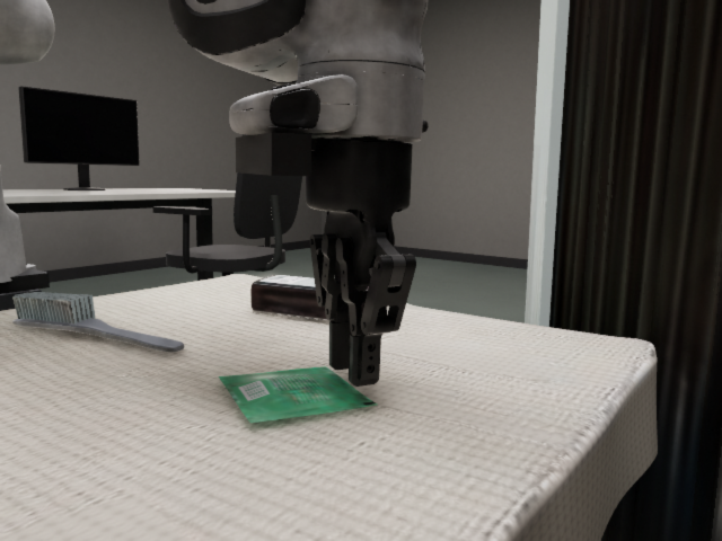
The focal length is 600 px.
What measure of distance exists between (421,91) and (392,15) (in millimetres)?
53

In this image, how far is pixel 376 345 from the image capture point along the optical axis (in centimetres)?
42.2

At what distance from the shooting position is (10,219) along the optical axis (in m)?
0.80

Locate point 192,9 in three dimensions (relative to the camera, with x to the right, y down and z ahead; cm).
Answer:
(-11.0, -17.0, 38.9)

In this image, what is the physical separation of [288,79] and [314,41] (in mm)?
112

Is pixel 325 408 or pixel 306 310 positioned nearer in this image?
pixel 325 408

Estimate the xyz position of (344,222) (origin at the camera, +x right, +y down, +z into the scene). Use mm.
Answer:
(-12, -34, 426)

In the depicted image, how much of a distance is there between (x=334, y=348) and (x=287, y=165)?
162 mm

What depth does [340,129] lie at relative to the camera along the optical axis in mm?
376

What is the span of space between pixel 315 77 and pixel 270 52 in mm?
55

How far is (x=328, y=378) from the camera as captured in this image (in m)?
0.46

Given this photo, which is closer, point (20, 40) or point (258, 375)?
point (258, 375)

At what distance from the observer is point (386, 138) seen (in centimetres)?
39.0

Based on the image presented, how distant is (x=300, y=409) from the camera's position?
394 mm

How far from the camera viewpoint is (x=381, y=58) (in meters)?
0.37

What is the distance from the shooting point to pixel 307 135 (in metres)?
0.36

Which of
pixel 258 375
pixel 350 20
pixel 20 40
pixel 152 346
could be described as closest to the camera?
pixel 350 20
